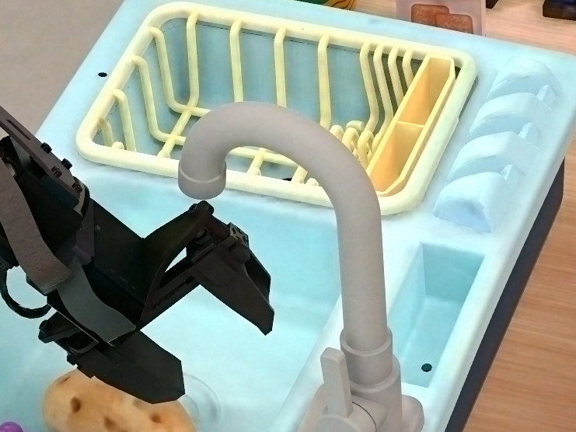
Input: Which is the closer of the two, the surface at x=199, y=192 or the yellow dish rack at pixel x=416, y=127?
Output: The surface at x=199, y=192.
Input: Which is the closer of the two, the gray faucet at pixel x=354, y=395 or the surface at x=556, y=71?
Output: The gray faucet at pixel x=354, y=395.
Input: Which is the closer of the two, the surface at x=448, y=313 or the surface at x=226, y=263?
Output: The surface at x=226, y=263.
Input: Which is the closer of the two, the surface at x=222, y=257 or the surface at x=358, y=119?
Output: The surface at x=222, y=257.
Input: Measure the yellow dish rack at pixel x=416, y=127 to the gray faucet at pixel x=354, y=395, straight line.
Output: 0.23 meters.
Input: Give the depth of the surface at x=184, y=410 relative to the camera.
Output: 1.37 meters.
Input: What distance is there between the surface at x=184, y=410 and the surface at x=358, y=119?
Output: 0.24 meters.
